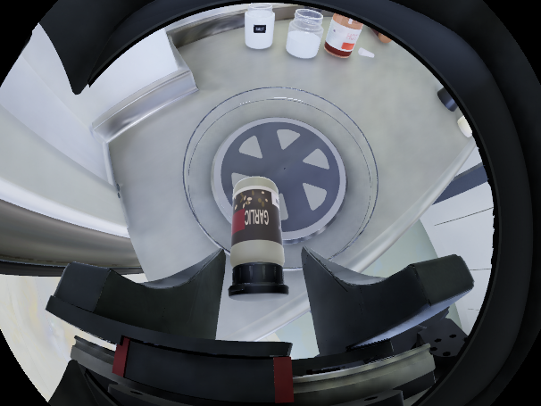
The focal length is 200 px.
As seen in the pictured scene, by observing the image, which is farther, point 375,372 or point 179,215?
point 179,215

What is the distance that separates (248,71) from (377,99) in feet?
0.713

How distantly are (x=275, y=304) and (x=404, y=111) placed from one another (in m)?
0.368

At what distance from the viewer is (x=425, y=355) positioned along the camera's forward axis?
0.025 meters

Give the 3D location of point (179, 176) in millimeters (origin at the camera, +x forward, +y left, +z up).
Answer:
(223, 107, 32)

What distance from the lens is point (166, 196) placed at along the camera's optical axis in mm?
215

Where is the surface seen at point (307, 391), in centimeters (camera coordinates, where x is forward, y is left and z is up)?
(2.4, -0.6, -3.2)

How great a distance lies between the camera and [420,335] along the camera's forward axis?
10.7 centimetres

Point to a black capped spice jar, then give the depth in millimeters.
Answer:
(256, 192), 160 millimeters

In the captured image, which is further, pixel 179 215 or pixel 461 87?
pixel 179 215

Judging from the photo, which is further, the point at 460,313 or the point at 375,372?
the point at 460,313

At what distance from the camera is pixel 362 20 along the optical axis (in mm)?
10

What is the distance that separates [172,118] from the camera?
24.5cm

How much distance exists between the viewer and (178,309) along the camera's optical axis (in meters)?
0.066

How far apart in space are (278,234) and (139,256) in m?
0.166

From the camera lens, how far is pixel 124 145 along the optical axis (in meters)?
0.231

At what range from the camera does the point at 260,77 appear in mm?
275

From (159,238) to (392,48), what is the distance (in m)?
0.640
